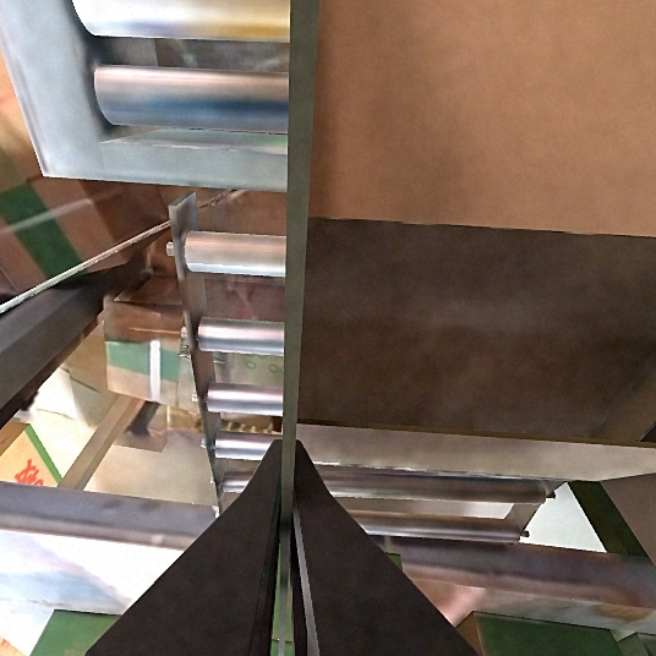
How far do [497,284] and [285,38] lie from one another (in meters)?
0.160

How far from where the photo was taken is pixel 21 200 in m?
0.626

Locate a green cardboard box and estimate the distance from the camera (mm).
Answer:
(65,634), 519 mm

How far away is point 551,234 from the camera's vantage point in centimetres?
15.6

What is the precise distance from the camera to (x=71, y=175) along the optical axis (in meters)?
0.211

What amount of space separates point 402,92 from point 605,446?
5.63 inches

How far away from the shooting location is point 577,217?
9.3 centimetres

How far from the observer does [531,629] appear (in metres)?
0.462

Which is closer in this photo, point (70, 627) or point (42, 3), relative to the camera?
point (42, 3)

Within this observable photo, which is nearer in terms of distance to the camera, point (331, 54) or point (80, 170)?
point (331, 54)

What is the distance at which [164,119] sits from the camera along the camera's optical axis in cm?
20.0

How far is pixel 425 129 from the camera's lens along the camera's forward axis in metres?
0.089

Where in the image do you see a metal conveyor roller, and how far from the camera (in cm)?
(241,94), 19.3 cm

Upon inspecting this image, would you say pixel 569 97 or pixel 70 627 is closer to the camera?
pixel 569 97

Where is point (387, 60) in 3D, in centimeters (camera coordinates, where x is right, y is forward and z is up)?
(1.3, 8.6, 6.0)

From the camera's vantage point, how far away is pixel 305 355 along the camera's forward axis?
0.190 m

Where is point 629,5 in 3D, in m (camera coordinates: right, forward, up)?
(0.065, 0.088, 0.070)

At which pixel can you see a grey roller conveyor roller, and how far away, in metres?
(384, 488), 0.397 metres

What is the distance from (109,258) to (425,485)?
69.8 centimetres

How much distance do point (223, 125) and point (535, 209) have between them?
7.00 inches
